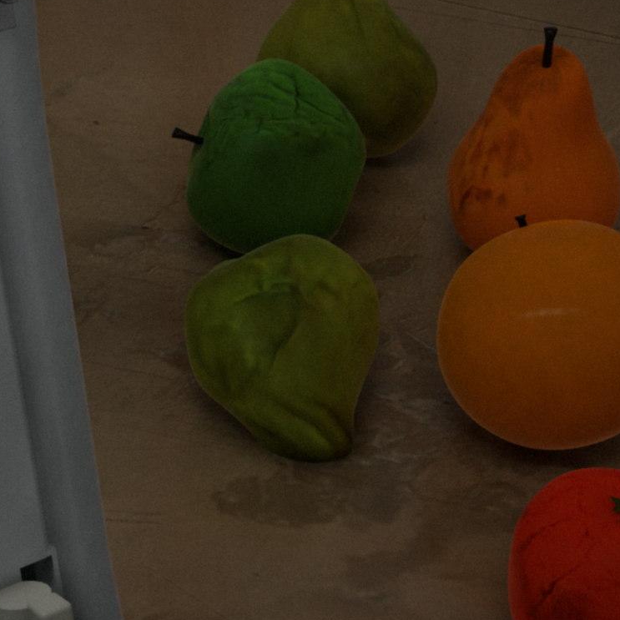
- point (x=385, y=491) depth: 69.5 cm.
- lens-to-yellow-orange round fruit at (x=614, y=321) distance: 67.3 cm.
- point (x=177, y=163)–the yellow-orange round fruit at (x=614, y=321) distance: 25.7 cm.
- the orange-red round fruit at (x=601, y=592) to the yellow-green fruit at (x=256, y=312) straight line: 15.8 cm.
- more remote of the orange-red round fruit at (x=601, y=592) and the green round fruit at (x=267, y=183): The green round fruit.
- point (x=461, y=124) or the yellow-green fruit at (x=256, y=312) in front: The yellow-green fruit at (x=256, y=312).
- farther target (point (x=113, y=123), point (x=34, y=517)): Point (x=113, y=123).
